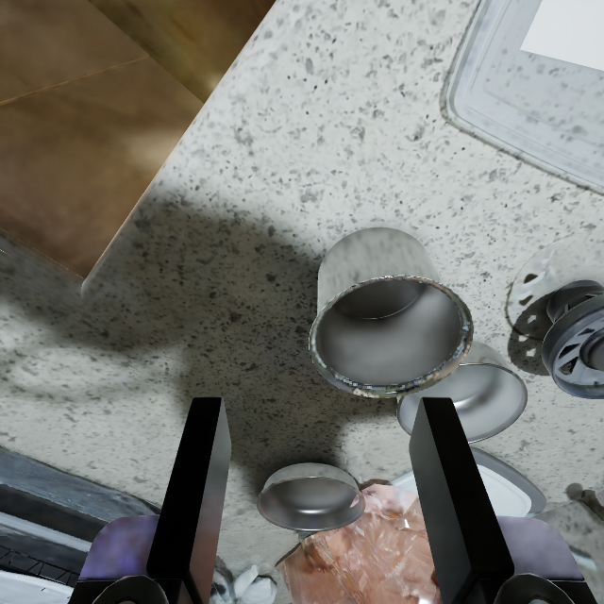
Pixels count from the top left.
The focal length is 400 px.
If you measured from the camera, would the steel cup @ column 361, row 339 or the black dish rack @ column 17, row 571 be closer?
The steel cup.
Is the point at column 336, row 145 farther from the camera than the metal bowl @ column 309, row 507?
No.
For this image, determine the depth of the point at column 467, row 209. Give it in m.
About 0.287 meters.
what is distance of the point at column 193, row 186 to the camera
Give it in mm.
About 280 millimeters.
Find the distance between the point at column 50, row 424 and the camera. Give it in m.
About 0.443 meters.
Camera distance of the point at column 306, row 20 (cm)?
About 22.3 centimeters.
